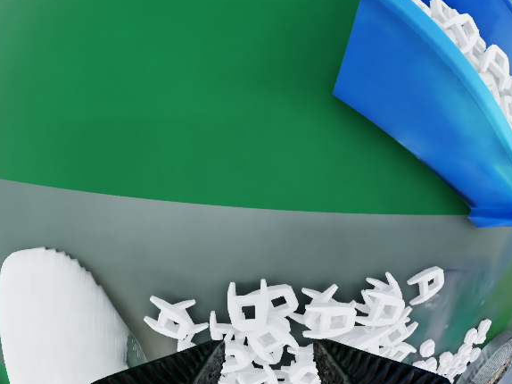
Test item: indicate whether pixel (213, 46) is located left or right of the gripper.
Options: left | right
left
Required end-effector translation to pixel (334, 13)?
Options: left 0.048 metres; up 0.183 metres; forward 0.064 metres | left 0.048 metres; down 0.183 metres; forward 0.064 metres | right 0.048 metres; up 0.183 metres; forward 0.064 metres | right 0.048 metres; down 0.183 metres; forward 0.064 metres
right 0.048 metres; up 0.183 metres; forward 0.064 metres
Give the vertical distance between the gripper's pointing direction and pixel (213, 46) in the hand-mounted camera view.
Options: up 0.150 metres | down 0.150 metres
up 0.150 metres
